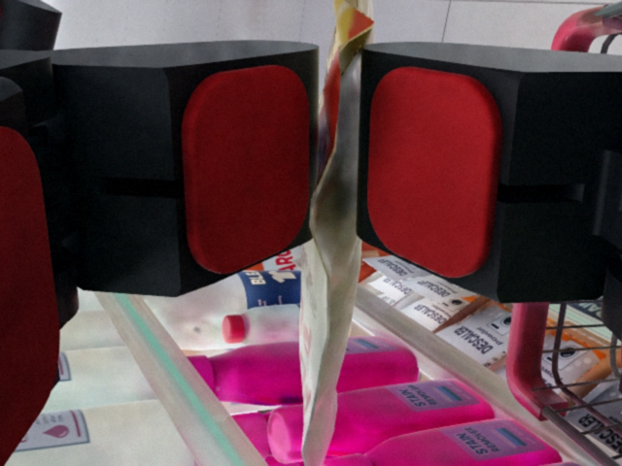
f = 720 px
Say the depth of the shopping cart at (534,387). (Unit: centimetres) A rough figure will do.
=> Around 61 centimetres
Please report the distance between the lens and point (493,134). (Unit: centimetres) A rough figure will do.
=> Around 11 centimetres
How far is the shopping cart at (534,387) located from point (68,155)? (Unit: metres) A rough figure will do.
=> Around 0.56 metres
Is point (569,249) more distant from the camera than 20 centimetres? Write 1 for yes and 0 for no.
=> 0
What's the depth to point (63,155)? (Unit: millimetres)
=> Around 110 millimetres
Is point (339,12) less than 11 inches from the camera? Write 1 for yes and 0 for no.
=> 1
